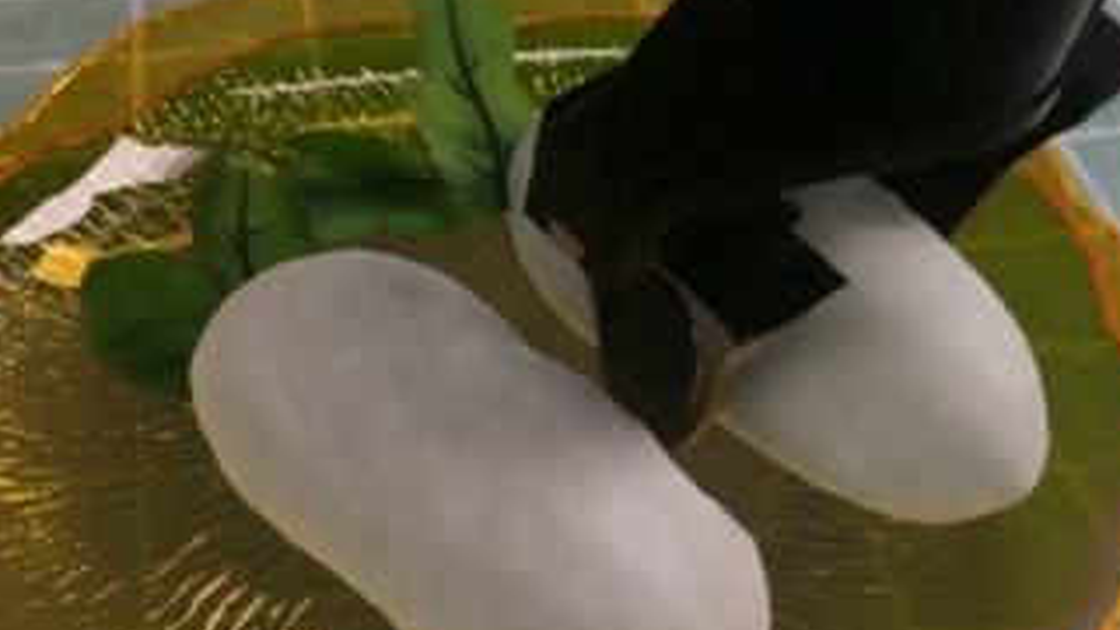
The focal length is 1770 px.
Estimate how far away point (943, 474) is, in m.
0.315
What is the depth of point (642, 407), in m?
0.334
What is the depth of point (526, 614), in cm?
27.4
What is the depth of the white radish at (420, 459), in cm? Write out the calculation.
Real size ≈ 5.1 cm
Opposite edges: (330, 566), (522, 339)
Size in the image = √((522 - 330)² + (566 - 339)²) = 297 px
Depth = focal length × real size / size in the image = 1770 × 5.1 / 297 = 30.4 cm
